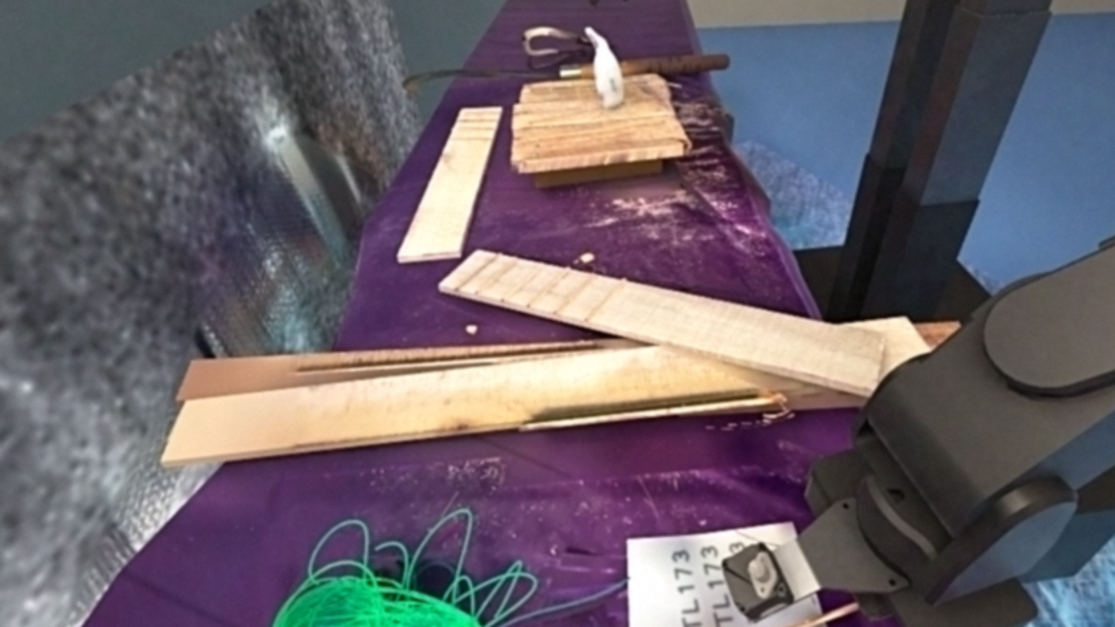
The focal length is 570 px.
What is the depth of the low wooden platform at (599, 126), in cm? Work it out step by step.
Physical span ~ 22.9 cm
Opposite edges: (513, 138), (677, 117)
Span in the image = sqrt((677 - 513)**2 + (138 - 117)**2) = 165 px
Depth = focal length * physical span / span in the image = 570 * 22.9 / 165 = 79.1 cm
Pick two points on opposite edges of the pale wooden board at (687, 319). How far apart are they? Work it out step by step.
Physical span ~ 43.6 cm
Opposite edges: (461, 264), (880, 367)
Span in the image = sqrt((880 - 461)**2 + (367 - 264)**2) = 431 px
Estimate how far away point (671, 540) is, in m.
0.403
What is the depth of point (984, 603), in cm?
27.5
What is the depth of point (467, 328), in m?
0.581
